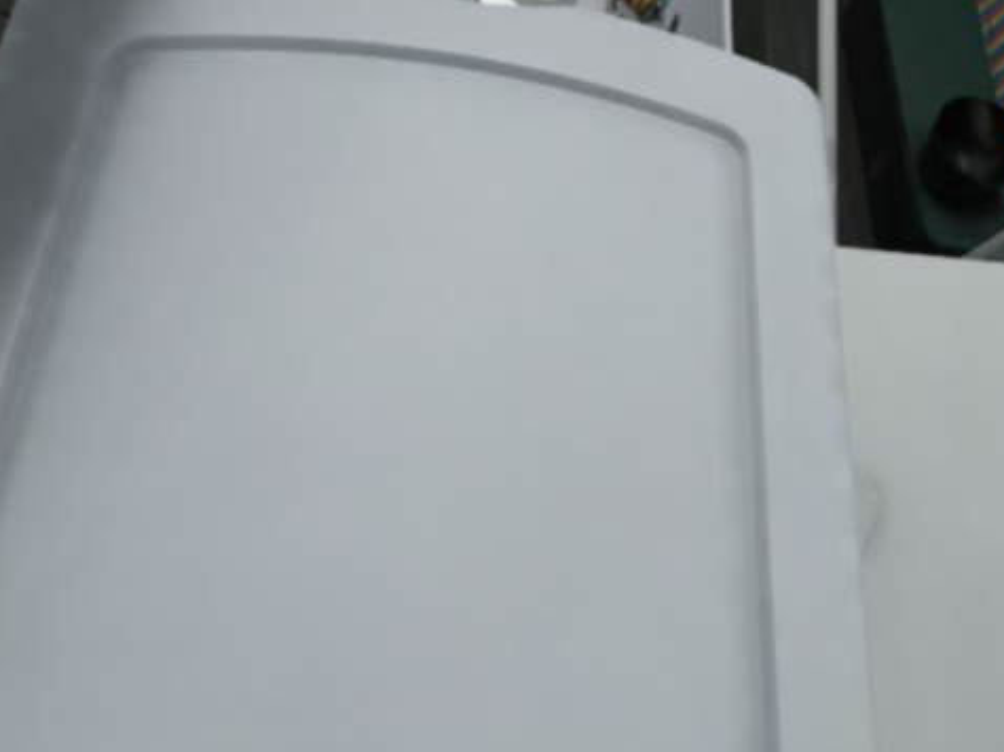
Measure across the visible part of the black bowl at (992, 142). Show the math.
Real size ≈ 14.6 cm
Edge pixels: (954, 194), (999, 105)
Apparent size = sqrt((999 - 954)^2 + (194 - 105)^2) = 100 px
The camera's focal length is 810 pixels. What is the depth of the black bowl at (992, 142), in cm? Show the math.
Depth = focal length * real size / apparent size = 810 * 14.6 / 100 = 118.3 cm
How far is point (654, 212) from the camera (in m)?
0.179
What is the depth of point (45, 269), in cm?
14.8
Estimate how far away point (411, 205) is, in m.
0.168
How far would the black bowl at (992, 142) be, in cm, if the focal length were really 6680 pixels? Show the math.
Depth = focal length * real size / apparent size = 6680 * 14.6 / 100 = 975.3 cm
